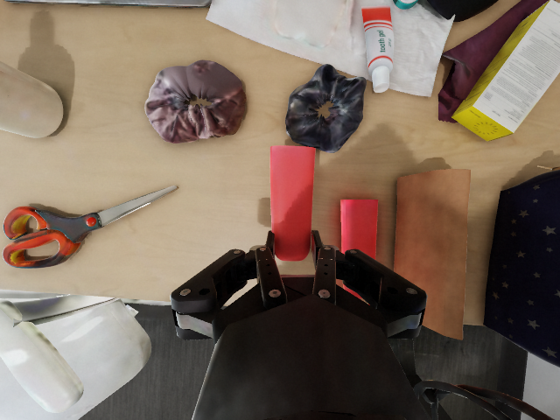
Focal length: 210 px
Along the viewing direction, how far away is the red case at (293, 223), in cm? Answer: Maybe 19.3 cm.
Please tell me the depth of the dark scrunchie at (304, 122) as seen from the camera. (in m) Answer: The depth is 0.239 m.
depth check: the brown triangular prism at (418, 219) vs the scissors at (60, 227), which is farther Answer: Probably the scissors.
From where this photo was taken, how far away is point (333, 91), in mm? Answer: That's 233 mm.
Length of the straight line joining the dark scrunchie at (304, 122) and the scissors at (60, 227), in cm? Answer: Straight line: 30.6 cm.
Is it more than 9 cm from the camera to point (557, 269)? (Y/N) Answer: Y.
